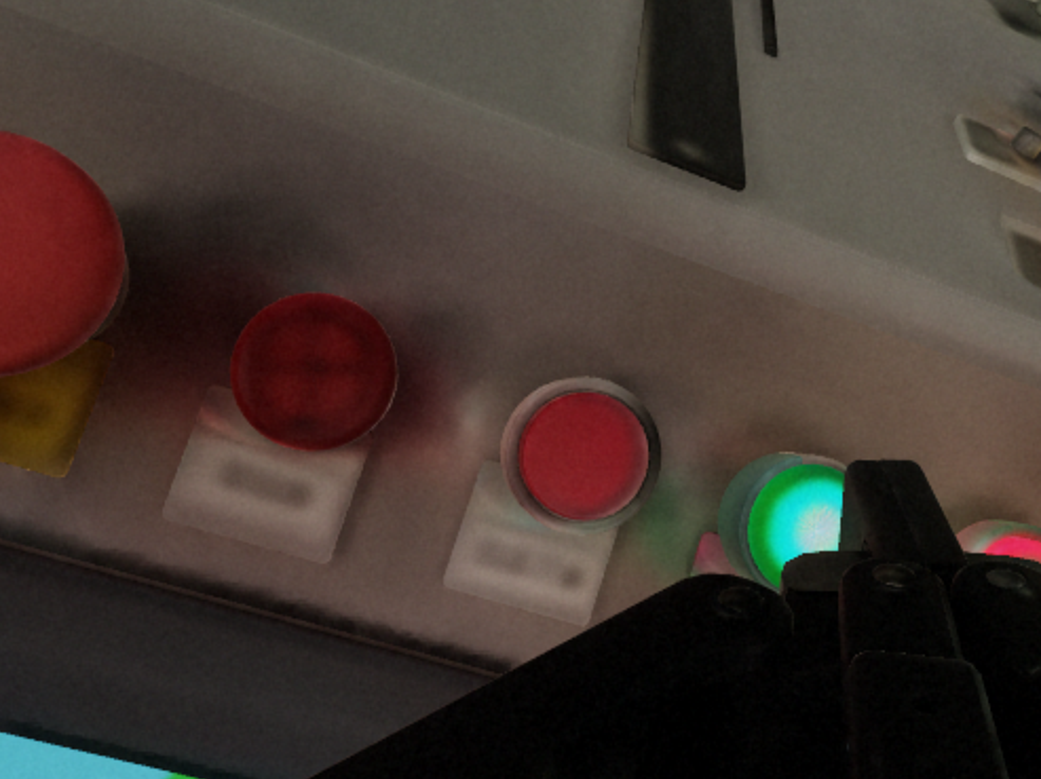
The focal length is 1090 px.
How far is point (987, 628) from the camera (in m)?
0.112
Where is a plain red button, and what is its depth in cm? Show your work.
Location: (579, 444)
Edges: (583, 392), (583, 521)
Size in the image = 521 - 392 = 129 px
Actual size ≈ 2.4 cm
Depth = focal length · actual size / size in the image = 1090 · 2.4 / 129 = 20.3 cm
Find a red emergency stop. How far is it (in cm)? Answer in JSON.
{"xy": [28, 267], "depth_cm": 16.5}
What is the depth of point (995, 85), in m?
0.395
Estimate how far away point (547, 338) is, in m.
0.221
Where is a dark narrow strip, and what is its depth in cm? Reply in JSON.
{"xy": [689, 28], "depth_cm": 29.8}
